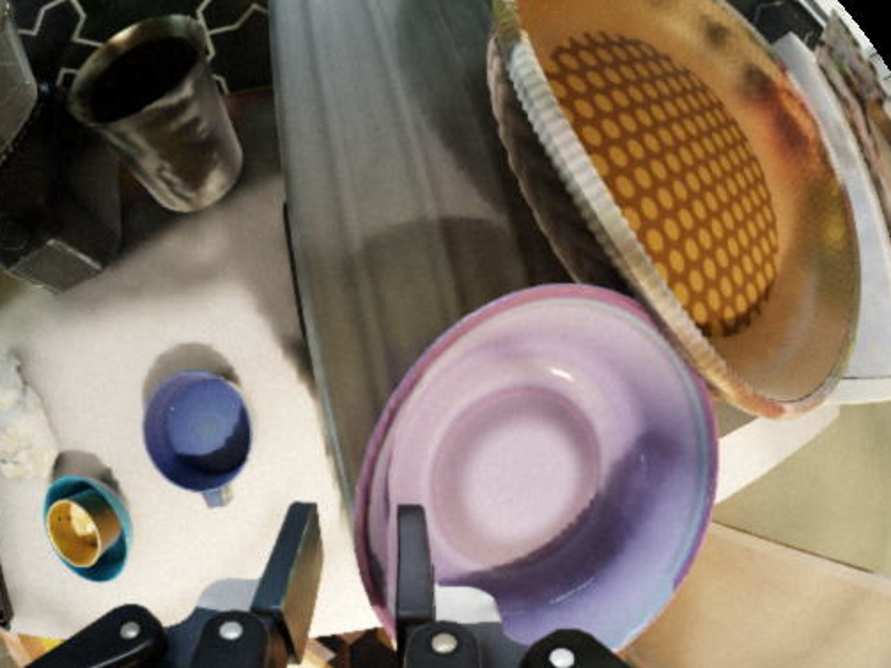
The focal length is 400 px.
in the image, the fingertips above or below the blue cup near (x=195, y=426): below
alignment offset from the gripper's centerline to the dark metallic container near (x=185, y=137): left 16.2 cm; up 17.5 cm
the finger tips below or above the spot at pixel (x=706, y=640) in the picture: above
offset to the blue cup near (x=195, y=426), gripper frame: left 19.0 cm; down 8.7 cm; forward 23.9 cm
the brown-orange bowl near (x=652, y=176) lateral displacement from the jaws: right 12.6 cm
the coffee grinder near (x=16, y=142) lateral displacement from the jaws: left 31.4 cm
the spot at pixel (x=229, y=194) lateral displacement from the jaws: left 17.1 cm
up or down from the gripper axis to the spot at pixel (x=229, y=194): up
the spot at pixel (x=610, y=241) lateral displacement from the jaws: right 6.4 cm
